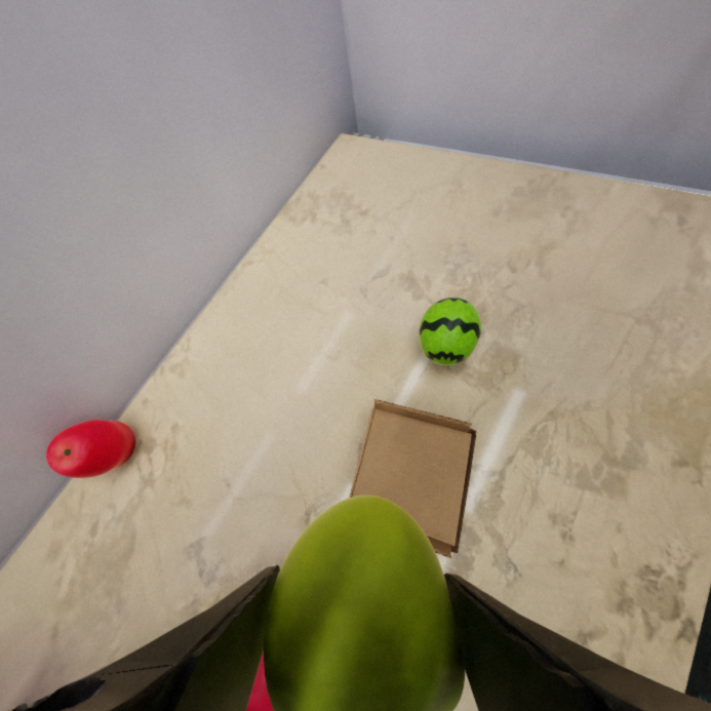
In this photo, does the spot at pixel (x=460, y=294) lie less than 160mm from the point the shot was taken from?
no
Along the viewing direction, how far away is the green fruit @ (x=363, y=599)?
It's roughly 2.4in from the lens.
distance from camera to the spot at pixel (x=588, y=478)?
Roughly 9.5in from the viewpoint.
